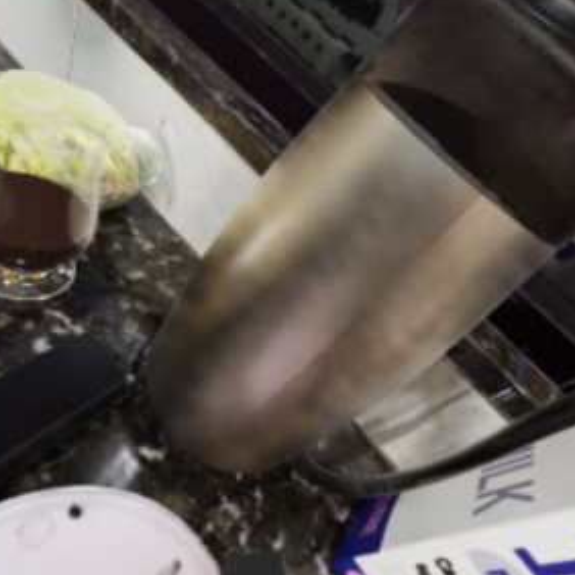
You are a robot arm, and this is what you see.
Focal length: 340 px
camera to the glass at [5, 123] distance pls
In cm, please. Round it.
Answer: around 18 centimetres
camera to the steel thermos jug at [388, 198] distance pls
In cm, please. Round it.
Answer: around 11 centimetres
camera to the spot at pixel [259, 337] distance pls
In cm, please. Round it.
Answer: around 14 centimetres
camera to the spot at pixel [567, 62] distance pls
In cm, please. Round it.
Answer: around 9 centimetres
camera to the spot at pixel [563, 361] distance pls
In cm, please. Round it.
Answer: around 26 centimetres
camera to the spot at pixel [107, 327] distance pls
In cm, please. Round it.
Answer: around 23 centimetres
